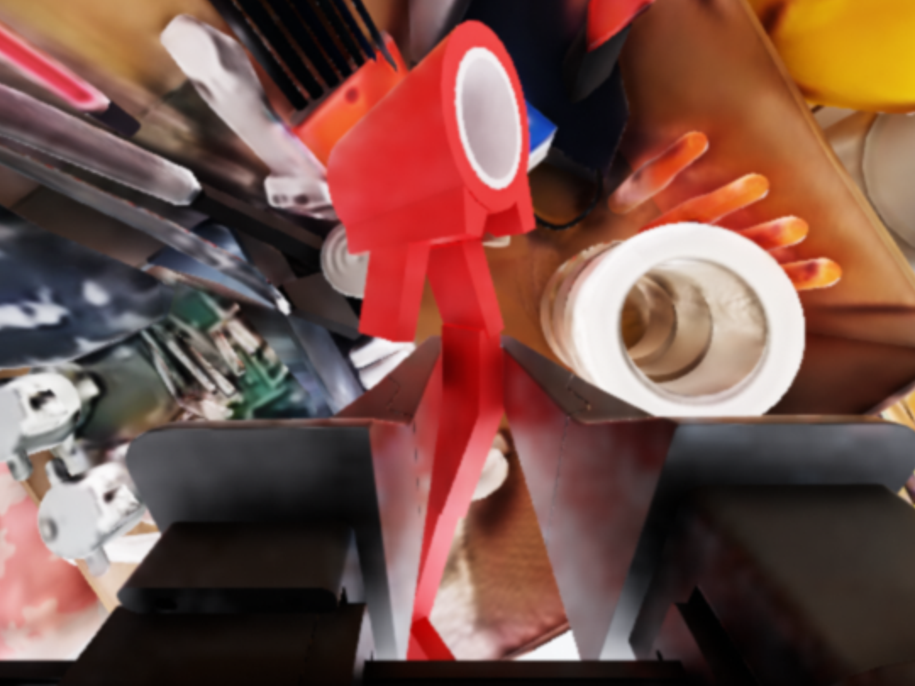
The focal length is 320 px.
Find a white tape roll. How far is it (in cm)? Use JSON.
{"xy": [749, 387], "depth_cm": 11.1}
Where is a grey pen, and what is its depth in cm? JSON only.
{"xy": [48, 131], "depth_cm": 8.8}
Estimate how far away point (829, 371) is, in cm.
12.0
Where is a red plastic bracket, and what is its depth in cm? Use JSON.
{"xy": [385, 187], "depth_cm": 7.4}
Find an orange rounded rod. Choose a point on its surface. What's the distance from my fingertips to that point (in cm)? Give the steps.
Where the fingertips would meet: pixel (464, 352), depth ~ 11.0 cm
Orange rounded rod: pixel (631, 188), depth ~ 15.9 cm
Forward = object depth - fingertip depth = 15.9 - 11.0 = 4.9 cm
Right of the fingertips ~ 8.8 cm
Down from the fingertips ~ -7.4 cm
Straight-line distance = sqrt(forward**2 + right**2 + down**2) = sqrt(4.9**2 + 8.8**2 + (-7.4)**2) = 12.5 cm
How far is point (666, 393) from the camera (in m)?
0.113
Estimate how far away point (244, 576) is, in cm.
3.5
